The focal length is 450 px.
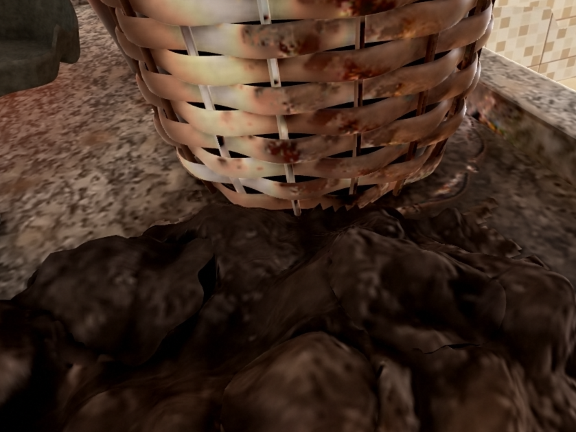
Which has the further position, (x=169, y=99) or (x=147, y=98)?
(x=147, y=98)

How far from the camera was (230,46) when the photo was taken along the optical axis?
5.76 inches

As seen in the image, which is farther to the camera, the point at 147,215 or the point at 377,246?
the point at 147,215

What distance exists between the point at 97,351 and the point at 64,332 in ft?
0.035

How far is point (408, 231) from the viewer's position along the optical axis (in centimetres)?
17.7

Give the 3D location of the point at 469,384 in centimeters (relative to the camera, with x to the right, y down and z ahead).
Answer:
(3.9, 3.6, 9.5)

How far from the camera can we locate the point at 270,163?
0.596 ft

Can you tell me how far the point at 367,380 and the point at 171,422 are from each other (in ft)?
0.131

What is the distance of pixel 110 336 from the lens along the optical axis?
5.22 inches

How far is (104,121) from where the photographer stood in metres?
0.308

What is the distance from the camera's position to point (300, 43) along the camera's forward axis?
140mm

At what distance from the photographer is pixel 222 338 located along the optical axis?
0.429 ft

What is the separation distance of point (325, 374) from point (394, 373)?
14 millimetres

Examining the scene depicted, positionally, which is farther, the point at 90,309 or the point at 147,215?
the point at 147,215

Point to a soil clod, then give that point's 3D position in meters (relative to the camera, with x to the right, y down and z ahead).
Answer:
[405, 303], at (0.029, 0.022, 0.111)

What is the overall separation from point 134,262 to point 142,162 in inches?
5.16

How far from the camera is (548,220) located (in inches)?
7.40

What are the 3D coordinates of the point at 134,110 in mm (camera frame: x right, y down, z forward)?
(-107, -74, 318)
